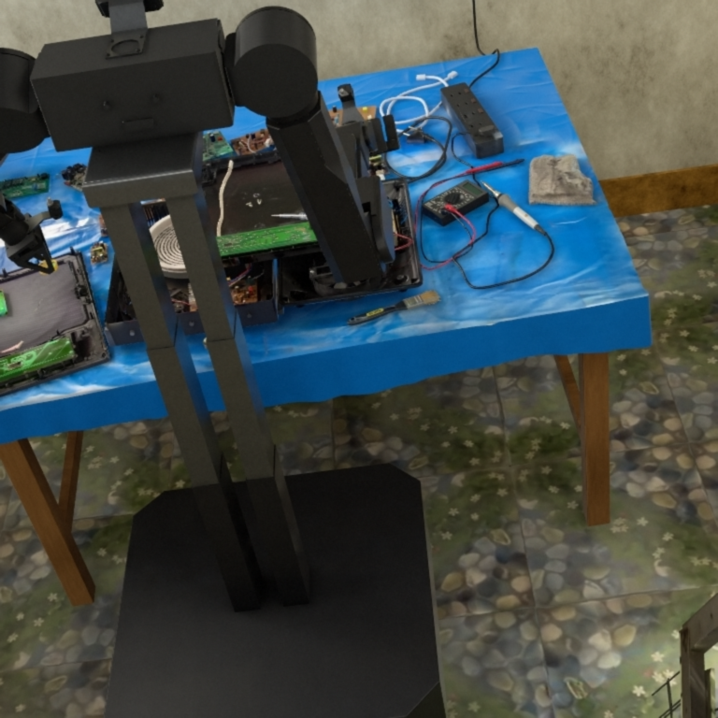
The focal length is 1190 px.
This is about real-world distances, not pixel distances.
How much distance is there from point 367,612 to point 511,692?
1.177 ft

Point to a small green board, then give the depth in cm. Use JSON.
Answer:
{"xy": [16, 191], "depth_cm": 274.2}

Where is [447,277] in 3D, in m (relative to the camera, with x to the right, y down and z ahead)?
(0.168, -0.156, 2.277)

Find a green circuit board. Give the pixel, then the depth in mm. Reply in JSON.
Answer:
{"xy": [280, 232], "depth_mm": 2320}

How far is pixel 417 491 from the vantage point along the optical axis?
2.435m

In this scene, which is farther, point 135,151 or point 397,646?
point 397,646

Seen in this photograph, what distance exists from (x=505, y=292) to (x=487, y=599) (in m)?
0.701

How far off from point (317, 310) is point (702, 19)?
1.496 meters

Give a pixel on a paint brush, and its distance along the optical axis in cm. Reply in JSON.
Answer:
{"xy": [423, 299], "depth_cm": 222.2}

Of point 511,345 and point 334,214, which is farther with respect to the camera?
point 511,345

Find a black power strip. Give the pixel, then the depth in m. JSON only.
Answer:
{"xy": [489, 136], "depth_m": 2.561}

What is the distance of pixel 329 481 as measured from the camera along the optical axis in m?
2.490

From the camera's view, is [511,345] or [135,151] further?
[511,345]

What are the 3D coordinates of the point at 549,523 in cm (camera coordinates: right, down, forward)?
(42.3, 36.4, 265.3)

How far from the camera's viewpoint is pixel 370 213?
1.950 m

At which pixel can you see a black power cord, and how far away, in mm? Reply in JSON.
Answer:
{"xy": [417, 135], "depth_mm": 2652}

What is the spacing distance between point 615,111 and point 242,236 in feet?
4.531

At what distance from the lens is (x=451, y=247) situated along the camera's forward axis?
234.8 centimetres

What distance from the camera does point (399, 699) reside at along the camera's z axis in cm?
207.5

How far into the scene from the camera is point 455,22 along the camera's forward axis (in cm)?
306.9

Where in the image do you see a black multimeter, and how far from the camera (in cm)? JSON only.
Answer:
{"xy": [477, 196], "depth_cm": 242.1}

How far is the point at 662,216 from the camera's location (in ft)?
11.295

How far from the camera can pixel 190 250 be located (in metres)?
1.724
